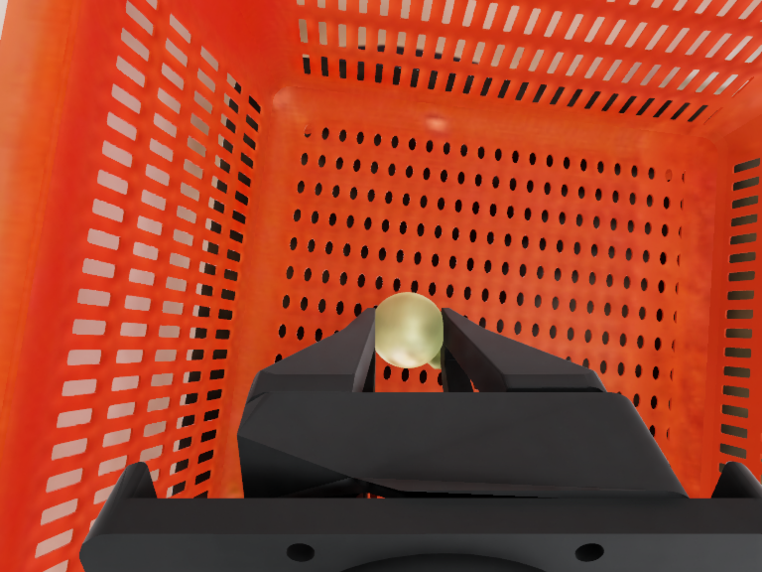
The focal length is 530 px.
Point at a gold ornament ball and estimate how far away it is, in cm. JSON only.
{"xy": [409, 314], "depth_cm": 16.1}
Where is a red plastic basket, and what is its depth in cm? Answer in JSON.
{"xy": [58, 71], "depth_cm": 11.4}
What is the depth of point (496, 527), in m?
0.07
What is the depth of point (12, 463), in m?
0.11
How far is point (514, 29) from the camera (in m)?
0.17
